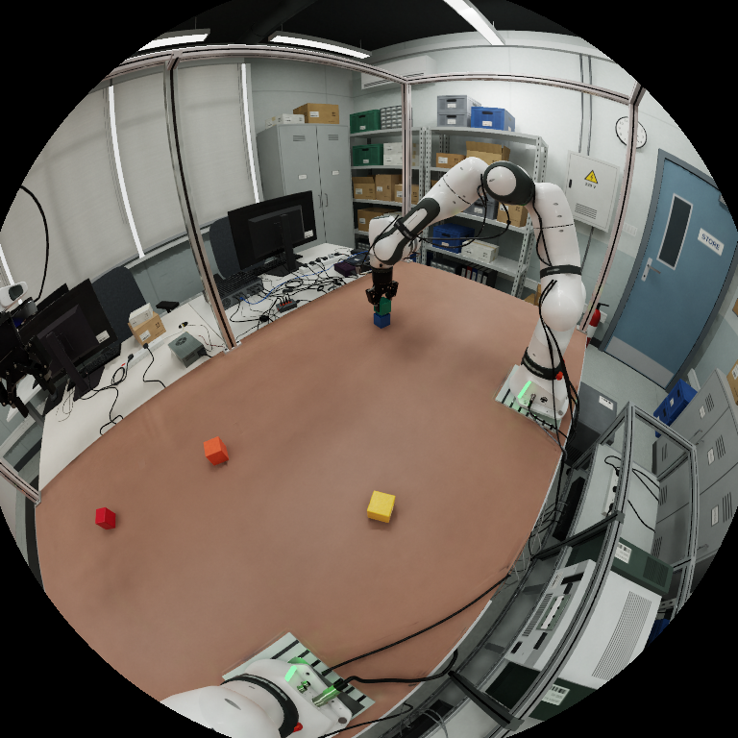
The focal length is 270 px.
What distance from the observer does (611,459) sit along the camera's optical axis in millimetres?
930

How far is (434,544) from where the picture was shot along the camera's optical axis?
48.4 cm

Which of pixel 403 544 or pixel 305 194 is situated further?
pixel 305 194

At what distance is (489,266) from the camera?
2.232m

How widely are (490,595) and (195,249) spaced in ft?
4.027

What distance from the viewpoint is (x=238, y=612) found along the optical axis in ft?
1.168

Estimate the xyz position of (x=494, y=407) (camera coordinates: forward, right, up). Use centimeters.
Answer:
(75.2, 37.7, -11.7)

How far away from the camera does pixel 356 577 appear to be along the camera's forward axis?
43.8 centimetres

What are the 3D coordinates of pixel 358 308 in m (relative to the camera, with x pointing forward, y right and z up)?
(1.187, -0.045, 0.267)

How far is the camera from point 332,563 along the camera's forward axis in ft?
1.510

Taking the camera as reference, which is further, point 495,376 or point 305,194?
point 305,194

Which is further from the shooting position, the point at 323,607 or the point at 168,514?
the point at 168,514

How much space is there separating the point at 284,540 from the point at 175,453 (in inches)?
17.51

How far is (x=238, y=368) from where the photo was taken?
919mm

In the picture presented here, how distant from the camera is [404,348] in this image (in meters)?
0.970

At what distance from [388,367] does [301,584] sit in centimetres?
68.5

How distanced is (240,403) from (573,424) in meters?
1.060
